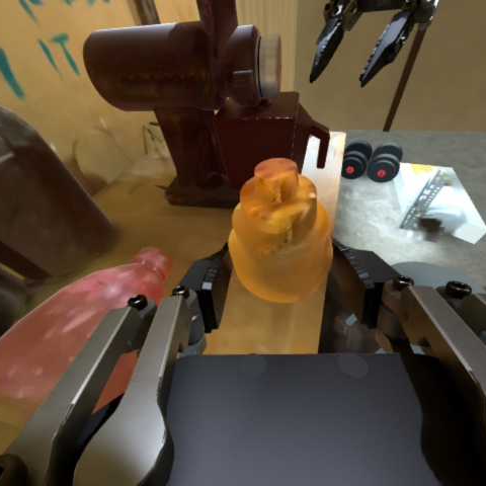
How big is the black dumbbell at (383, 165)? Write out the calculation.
Physical span ≈ 30.4 cm
Endpoints: (377, 182), (393, 142)
Span in the image = √((393 − 377)² + (182 − 142)²) = 43 px
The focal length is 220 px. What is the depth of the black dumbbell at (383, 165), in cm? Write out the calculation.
Distance from the camera = focal length × physical span / span in the image = 220 × 30.4 / 43 = 155.5 cm
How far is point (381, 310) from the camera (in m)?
0.071
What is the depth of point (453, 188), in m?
1.290
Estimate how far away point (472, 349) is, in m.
0.038
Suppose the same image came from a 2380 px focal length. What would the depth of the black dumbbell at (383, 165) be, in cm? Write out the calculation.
Distance from the camera = focal length × physical span / span in the image = 2380 × 30.4 / 43 = 1682.6 cm
